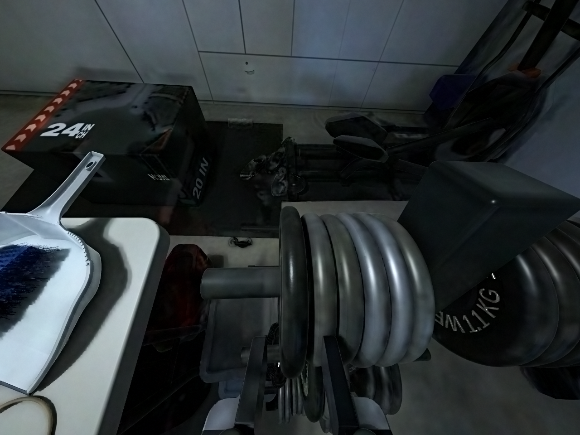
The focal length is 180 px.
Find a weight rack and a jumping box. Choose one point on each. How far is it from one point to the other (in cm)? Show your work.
Weight rack: pixel (480, 204), depth ≈ 9.1 cm
Jumping box: pixel (161, 145), depth ≈ 93.0 cm
Offset in the image plane ≈ 84.1 cm
Depth offset = 93.0 − 9.1 = 83.9 cm
Distance = √(offset in the image plane² + depth offset²) = √(84.1² + 83.9²) = 118.8 cm
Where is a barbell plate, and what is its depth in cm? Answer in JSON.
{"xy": [295, 261], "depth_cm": 10.3}
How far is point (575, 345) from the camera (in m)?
0.11
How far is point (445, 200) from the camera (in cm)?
11.0
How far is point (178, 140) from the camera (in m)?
1.06
